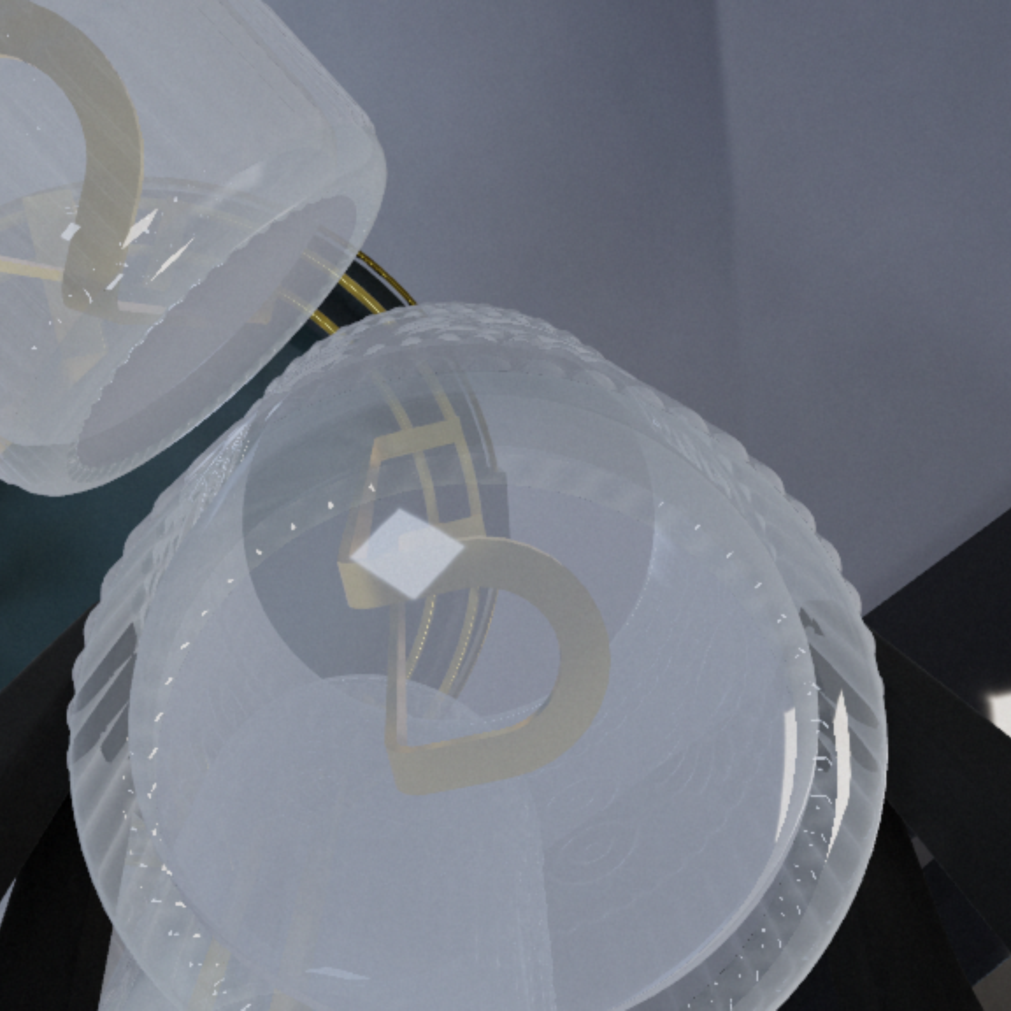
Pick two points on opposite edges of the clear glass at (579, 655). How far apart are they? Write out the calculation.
Actual size: about 6.3 cm
Edge pixels: (79, 655), (873, 655)
Size in pixels = 873 - 79 = 794 px
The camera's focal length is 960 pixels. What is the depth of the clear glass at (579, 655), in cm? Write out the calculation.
Depth = focal length * actual size / size in pixels = 960 * 6.3 / 794 = 7.6 cm
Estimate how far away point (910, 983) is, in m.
0.087
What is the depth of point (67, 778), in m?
0.085
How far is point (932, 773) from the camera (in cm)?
7.7
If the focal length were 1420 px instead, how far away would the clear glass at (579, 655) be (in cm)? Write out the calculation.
Depth = focal length * actual size / size in pixels = 1420 * 6.3 / 794 = 11.3 cm
